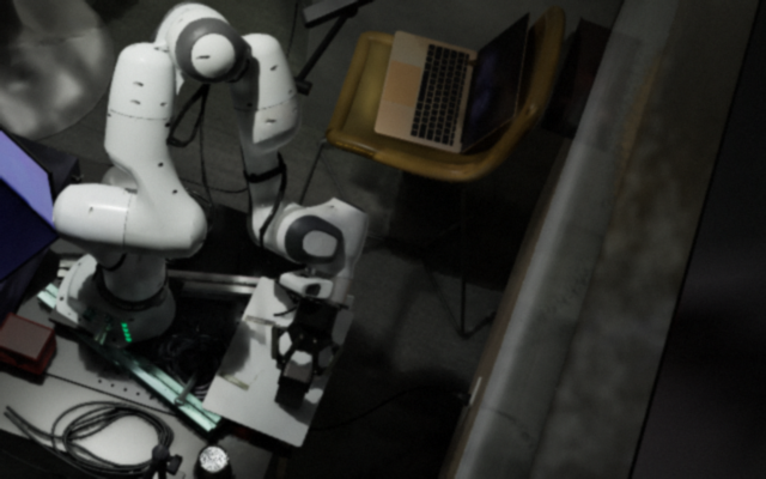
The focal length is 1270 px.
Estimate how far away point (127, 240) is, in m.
2.112
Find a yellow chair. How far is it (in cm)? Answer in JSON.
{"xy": [371, 64], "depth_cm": 307.5}
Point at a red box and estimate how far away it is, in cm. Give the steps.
Pixel: (22, 340)
Opposite edges: (17, 366), (33, 322)
Size in the image = √((33 − 17)² + (366 − 322)²) = 47 px
True size ≈ 8.9 cm
Depth = focal length × true size / size in the image = 1270 × 8.9 / 47 = 240.5 cm
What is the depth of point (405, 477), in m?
3.343
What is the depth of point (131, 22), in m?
3.958
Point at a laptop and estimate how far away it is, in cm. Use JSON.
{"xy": [464, 102], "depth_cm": 302.9}
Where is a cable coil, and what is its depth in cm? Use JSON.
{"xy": [135, 411], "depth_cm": 238.9}
